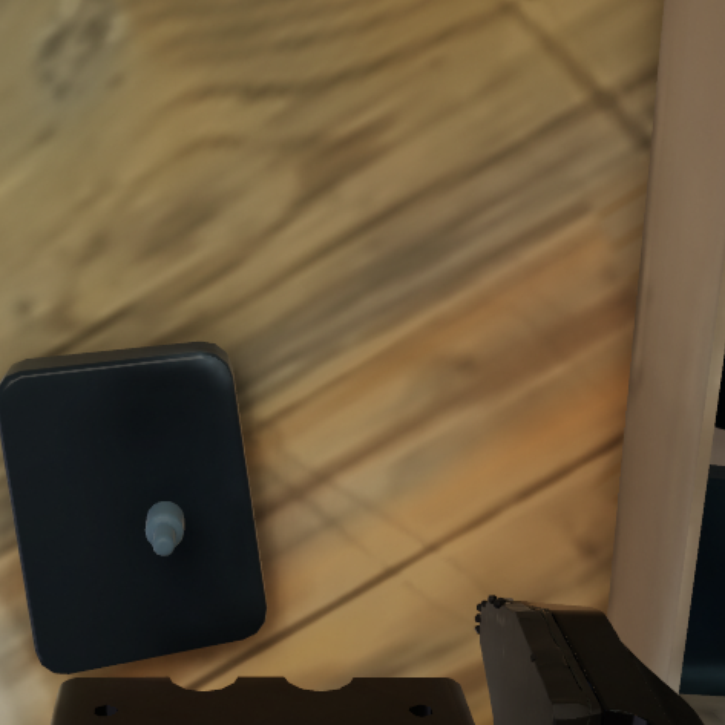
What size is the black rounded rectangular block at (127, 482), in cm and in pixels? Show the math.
True span: about 6.3 cm
Edges: (108, 351), (154, 657)
Apparent span = sqrt((154 - 108)^2 + (657 - 351)^2) = 309 px
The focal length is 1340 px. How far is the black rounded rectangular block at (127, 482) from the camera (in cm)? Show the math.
Depth = focal length * true span / apparent span = 1340 * 6.3 / 309 = 27.3 cm
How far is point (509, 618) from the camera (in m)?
0.172
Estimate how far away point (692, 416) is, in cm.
22.5
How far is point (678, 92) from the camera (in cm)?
24.4
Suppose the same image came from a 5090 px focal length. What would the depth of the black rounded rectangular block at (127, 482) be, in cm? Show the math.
Depth = focal length * true span / apparent span = 5090 * 6.3 / 309 = 103.8 cm
